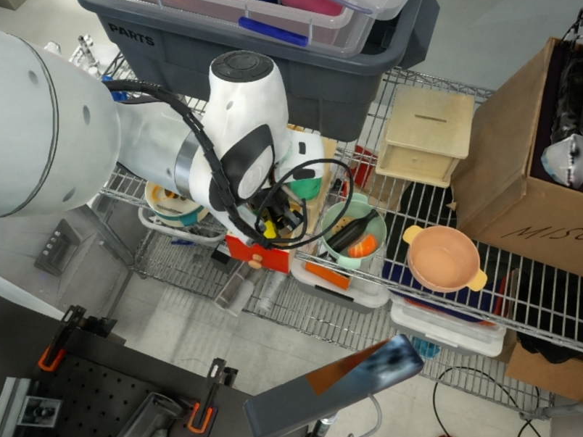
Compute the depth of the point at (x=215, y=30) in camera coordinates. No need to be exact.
73 cm
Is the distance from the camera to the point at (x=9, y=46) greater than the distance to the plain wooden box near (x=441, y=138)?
no
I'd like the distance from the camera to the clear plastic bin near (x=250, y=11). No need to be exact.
70 cm
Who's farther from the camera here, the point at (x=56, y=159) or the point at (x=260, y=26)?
the point at (x=260, y=26)
